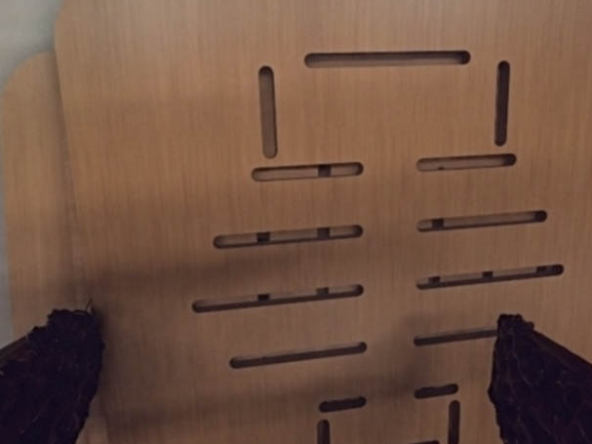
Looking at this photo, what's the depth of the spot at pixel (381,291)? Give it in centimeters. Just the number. 11.4
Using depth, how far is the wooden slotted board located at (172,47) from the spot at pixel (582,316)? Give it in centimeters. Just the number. 12.4
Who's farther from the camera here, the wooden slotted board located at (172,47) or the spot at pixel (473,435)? spot at pixel (473,435)
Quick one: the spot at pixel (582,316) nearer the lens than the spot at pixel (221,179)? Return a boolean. false
